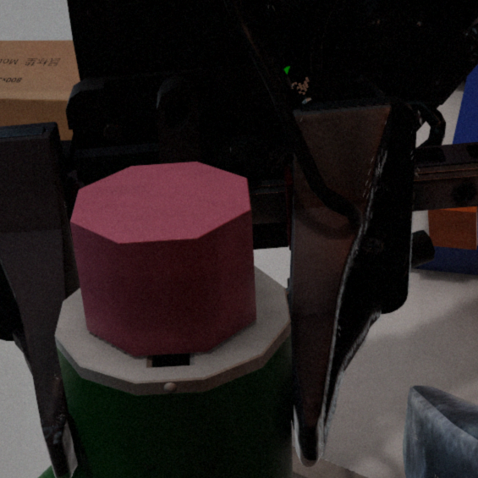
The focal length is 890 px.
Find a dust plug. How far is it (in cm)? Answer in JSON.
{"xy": [175, 244], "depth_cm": 14.0}
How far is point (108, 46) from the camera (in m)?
0.225
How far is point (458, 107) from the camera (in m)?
0.619
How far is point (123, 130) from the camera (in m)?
0.235
